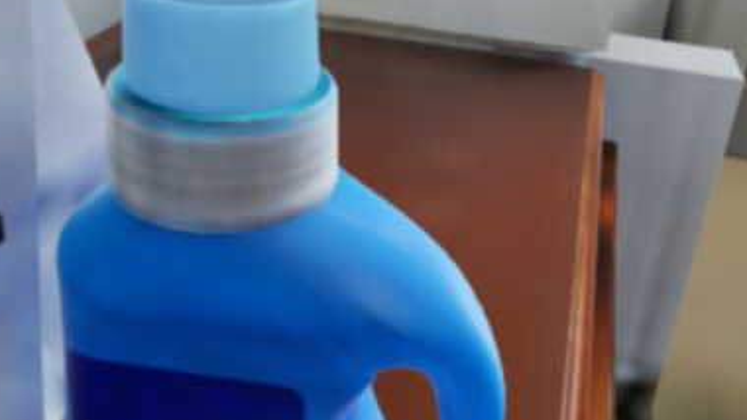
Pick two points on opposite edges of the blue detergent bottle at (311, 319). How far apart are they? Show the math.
Actual size ≈ 12.1 cm
Edges: (61, 319), (485, 319)
Size in pixels = 485 − 61 = 424 px
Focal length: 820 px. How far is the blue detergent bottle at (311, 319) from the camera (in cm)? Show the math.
Distance = focal length × actual size / size in pixels = 820 × 12.1 / 424 = 23.4 cm
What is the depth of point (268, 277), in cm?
22.1
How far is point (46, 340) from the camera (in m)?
0.374
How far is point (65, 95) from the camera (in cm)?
33.9
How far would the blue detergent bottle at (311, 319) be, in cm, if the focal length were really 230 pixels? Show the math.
Distance = focal length × actual size / size in pixels = 230 × 12.1 / 424 = 6.6 cm
